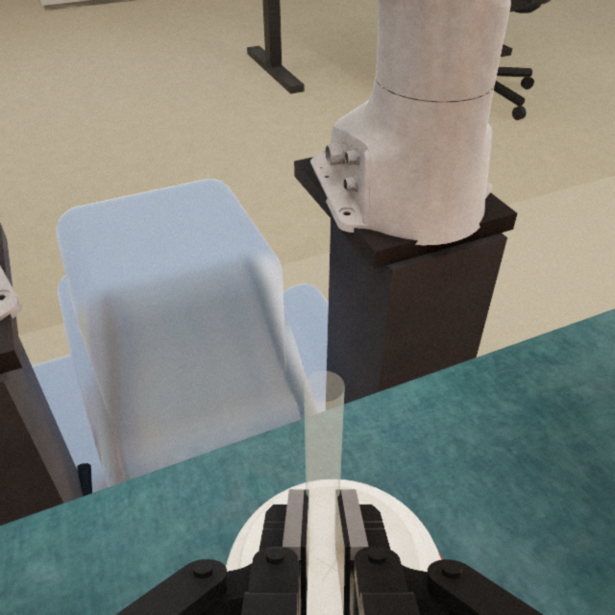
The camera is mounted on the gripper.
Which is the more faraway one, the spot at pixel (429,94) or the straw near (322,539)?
spot at pixel (429,94)

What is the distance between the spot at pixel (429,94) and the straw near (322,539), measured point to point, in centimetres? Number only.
42.2

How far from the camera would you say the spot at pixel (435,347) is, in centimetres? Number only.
71.0

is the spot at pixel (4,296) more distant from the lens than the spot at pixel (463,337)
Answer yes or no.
no

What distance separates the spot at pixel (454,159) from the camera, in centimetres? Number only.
56.1

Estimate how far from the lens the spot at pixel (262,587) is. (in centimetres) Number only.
14.7

